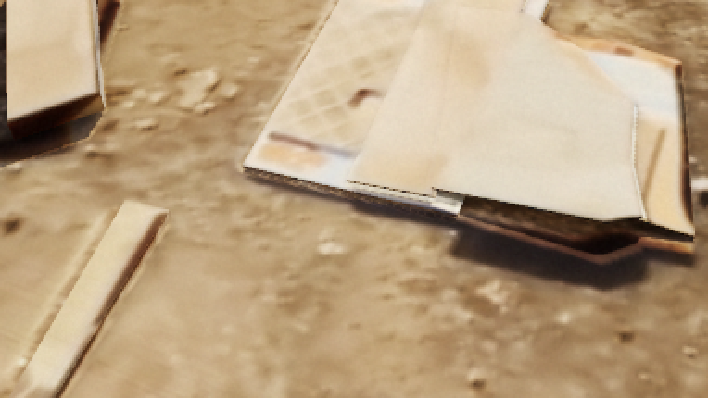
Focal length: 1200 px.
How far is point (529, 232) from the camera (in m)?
1.116
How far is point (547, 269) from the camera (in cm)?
108.6
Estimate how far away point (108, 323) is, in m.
1.067
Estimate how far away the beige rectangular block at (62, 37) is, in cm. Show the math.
True size ≈ 9.6 cm
Edge pixels: (7, 42), (99, 34)
Size in pixels = √((99 − 7)² + (42 − 34)²) = 92 px
Distance from the camera = focal length × true size ÷ size in pixels = 1200 × 9.6 ÷ 92 = 125.2 cm
